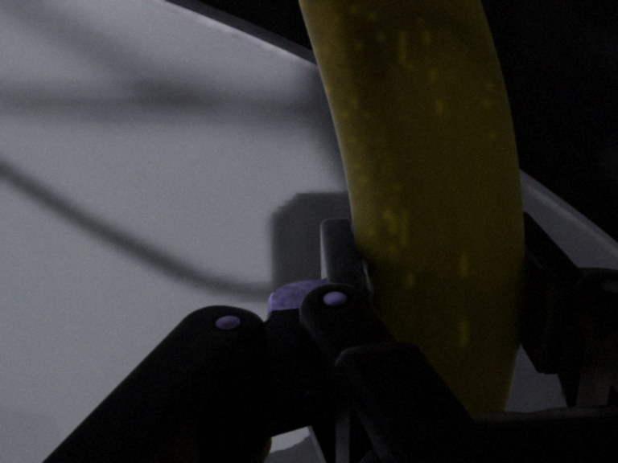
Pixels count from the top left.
In this picture, how far from the camera is the spot at pixel (597, 179), in cm? 100.0 cm.
In this picture, how far from the camera is the spot at pixel (190, 179), in cm? 19.7 cm.
In this picture, how far from the camera is the spot at pixel (323, 297), in cm? 12.2 cm.
